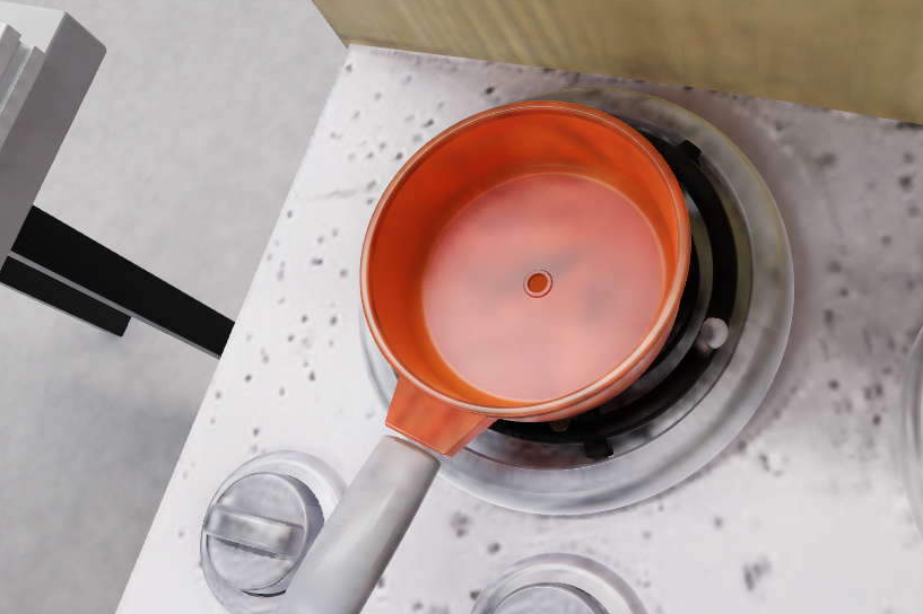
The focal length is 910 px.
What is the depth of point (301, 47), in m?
1.156
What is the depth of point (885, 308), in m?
0.254
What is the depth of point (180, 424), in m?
1.037
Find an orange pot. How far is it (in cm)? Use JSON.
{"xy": [513, 226], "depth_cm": 27.2}
